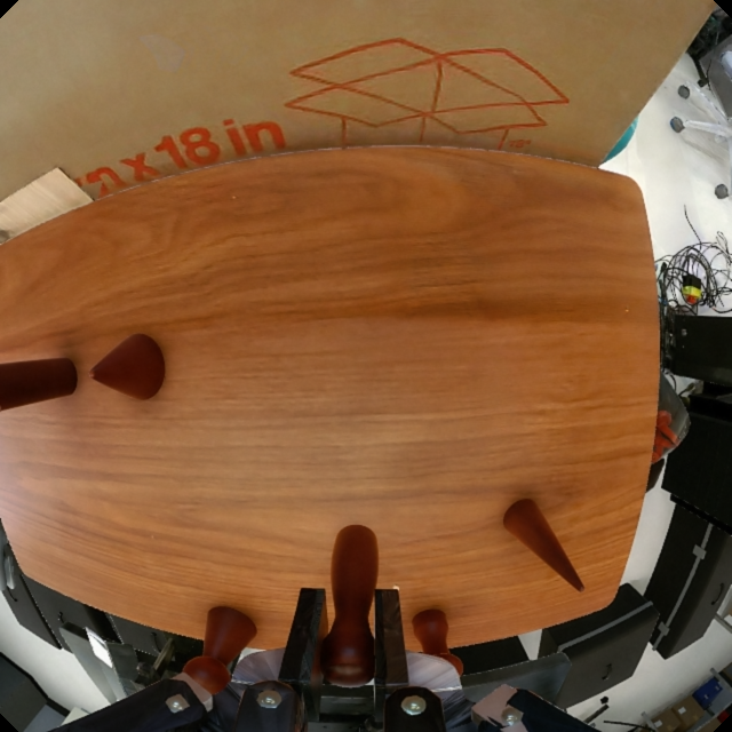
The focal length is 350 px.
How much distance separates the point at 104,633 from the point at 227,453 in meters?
1.41

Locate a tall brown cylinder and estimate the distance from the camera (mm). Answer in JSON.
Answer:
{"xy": [60, 383], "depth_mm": 162}

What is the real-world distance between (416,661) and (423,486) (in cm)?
12.4

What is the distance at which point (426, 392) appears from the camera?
17.9cm

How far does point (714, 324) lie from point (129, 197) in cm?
133.3

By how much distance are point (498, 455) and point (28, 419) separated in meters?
0.35

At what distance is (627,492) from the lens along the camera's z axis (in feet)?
0.60

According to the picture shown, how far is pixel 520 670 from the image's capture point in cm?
22.3

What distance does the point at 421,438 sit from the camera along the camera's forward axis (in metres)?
0.18

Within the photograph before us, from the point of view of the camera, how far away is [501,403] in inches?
7.07

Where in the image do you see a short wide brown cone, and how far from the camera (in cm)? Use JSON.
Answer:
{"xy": [140, 370], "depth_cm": 16.1}

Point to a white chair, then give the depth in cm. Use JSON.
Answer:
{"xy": [674, 124], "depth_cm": 80.9}

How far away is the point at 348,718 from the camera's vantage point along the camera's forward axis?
0.703 ft

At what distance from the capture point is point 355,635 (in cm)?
7.3

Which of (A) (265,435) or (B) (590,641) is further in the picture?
(B) (590,641)

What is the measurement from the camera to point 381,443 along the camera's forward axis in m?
0.18

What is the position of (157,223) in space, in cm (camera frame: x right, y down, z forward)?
(-12.6, -8.6, 17.2)

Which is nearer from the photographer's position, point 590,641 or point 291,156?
point 291,156

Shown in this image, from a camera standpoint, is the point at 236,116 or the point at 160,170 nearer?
the point at 236,116

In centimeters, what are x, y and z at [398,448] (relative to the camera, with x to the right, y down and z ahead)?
(1.7, 4.4, 18.2)

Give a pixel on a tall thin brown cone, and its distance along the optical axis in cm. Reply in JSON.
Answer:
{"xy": [523, 522], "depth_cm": 16.7}
